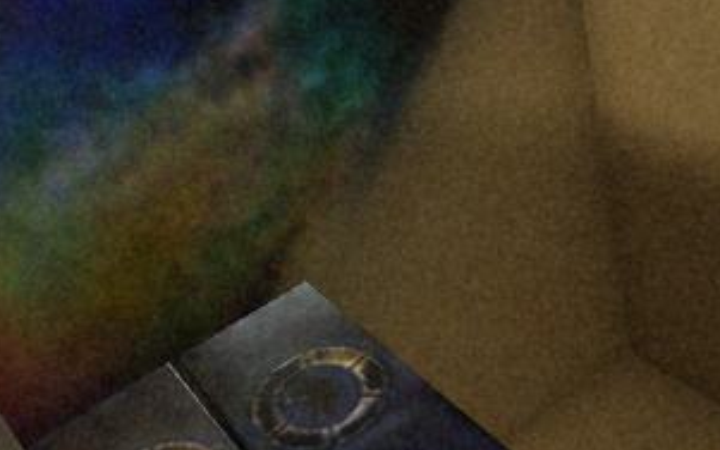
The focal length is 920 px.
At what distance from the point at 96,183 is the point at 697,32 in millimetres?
175

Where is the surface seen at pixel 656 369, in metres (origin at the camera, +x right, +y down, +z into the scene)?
(0.124, 0.060, 0.378)

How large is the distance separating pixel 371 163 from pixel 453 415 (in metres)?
0.096

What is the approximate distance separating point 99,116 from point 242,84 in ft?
0.128

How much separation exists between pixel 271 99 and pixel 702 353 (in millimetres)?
199

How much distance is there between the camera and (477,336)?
1.099 feet

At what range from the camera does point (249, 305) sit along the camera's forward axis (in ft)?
0.900

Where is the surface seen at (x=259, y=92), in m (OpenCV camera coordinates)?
(-0.027, -0.036, 0.250)

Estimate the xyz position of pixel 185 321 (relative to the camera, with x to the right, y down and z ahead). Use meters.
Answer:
(-0.051, 0.028, 0.264)

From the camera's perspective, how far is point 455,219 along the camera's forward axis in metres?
0.308

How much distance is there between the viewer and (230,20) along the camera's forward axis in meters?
0.238

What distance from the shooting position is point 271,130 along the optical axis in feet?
0.842

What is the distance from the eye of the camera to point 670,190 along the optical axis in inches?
12.40

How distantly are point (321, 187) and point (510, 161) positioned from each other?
0.075 meters

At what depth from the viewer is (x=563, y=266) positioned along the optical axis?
0.348 m

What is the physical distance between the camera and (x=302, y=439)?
0.216 m

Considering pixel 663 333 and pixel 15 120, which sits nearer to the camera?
pixel 15 120

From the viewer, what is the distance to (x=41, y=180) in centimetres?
22.7

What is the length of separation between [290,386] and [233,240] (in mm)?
51
